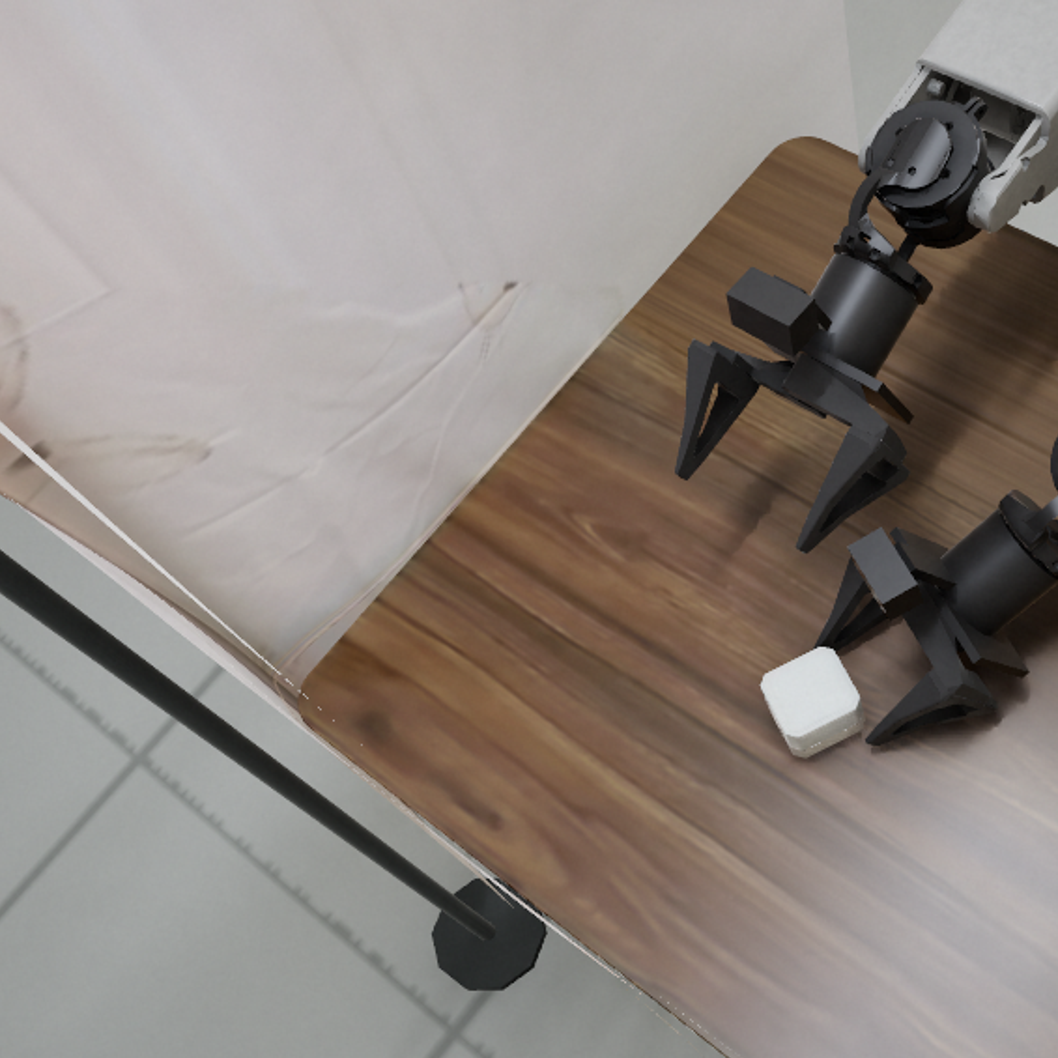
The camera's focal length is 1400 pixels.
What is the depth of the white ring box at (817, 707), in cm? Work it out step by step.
Actual span: about 6.1 cm
Edge pixels: (793, 659), (835, 743)
Span in pixels = sqrt((835 - 793)^2 + (743 - 659)^2) = 94 px
Distance from the camera = focal length * actual span / span in pixels = 1400 * 6.1 / 94 = 90.9 cm
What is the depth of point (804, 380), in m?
0.791
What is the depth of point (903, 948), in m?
0.843
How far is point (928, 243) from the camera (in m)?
0.825
